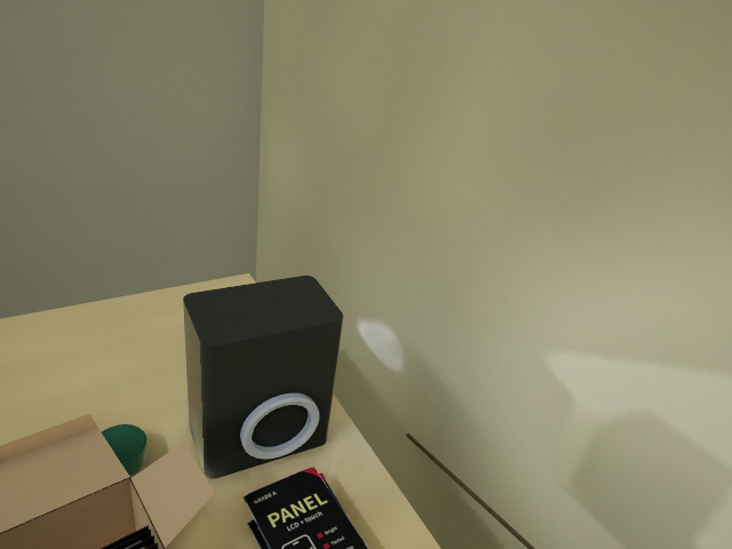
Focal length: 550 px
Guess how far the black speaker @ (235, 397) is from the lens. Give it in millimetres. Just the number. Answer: 604
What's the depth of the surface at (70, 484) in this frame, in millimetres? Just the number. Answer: 524
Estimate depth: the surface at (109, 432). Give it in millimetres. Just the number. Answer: 654
